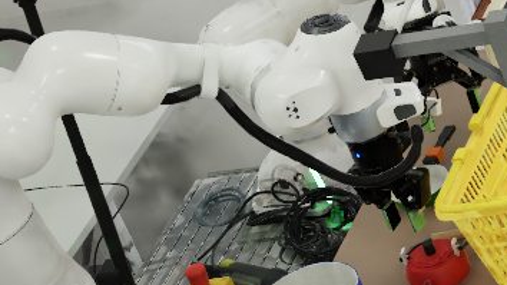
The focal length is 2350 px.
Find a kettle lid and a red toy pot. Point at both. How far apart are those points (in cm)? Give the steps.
Kettle lid: at (438, 255), depth ≈ 345.2 cm
Red toy pot: at (438, 281), depth ≈ 343.2 cm
Offset across the image ≈ 3.6 cm
Depth offset = 345.2 - 343.2 = 2.0 cm
Straight-line distance = √(offset across the image² + depth offset²) = √(3.6² + 2.0²) = 4.1 cm
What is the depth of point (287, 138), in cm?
396.0
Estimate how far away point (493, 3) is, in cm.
377.8
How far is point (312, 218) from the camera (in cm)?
399.2
